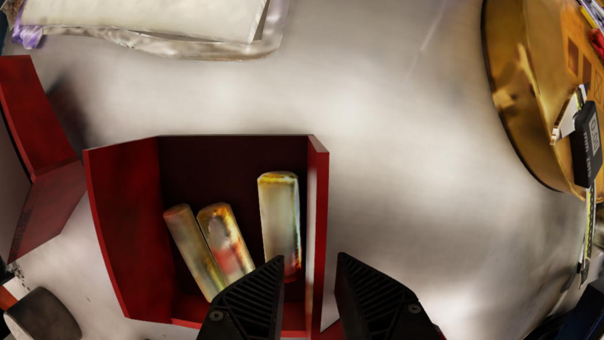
Does reaching the grey cylinder located at x=63, y=316 mean moving the hand left or right?
Left
Would a move to the left bring the gripper in line with the pale tube located at x=282, y=215?
Yes
Fingertips to point x=60, y=263: how far? Use cm.
26.7 cm
how far point x=503, y=146 from gripper fingers
Use cm.
17.3 cm
